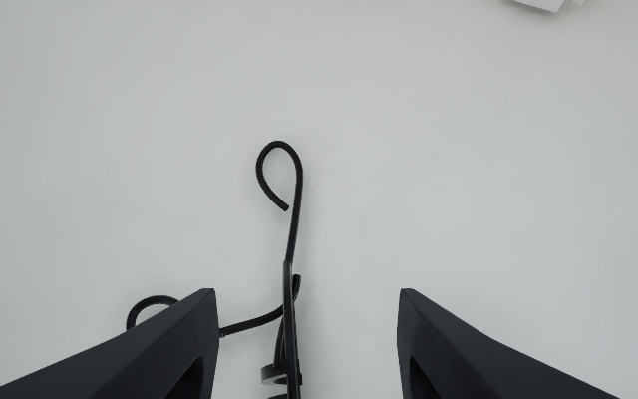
Straight-line range from the fingertips to the spot at pixel <292, 339>: 3.2 centimeters.
Laterally, the spot at pixel <291, 312> lies away from the gripper tips by 0.5 centimeters left.
The distance from the fingertips to the spot at pixel <259, 160> is 9.8 centimeters.
Counting only the direction the gripper points, the spot at pixel <291, 312> is ahead of the jaw tips by 2.7 centimeters.
